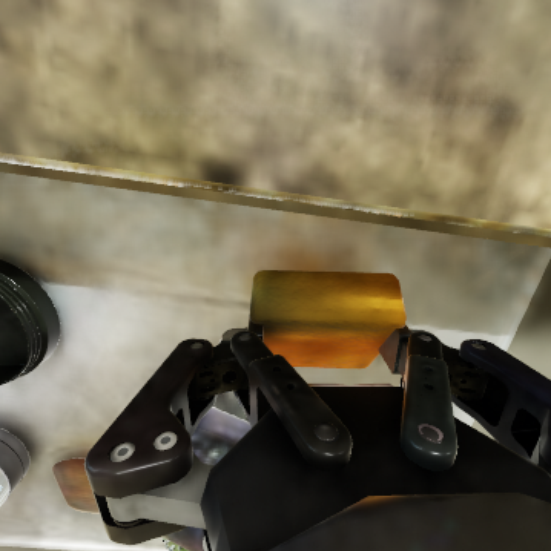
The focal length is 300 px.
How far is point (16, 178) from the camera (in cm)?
19.1
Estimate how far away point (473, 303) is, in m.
0.23
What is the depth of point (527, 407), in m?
0.09
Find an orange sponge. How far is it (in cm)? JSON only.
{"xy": [358, 326], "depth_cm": 13.4}
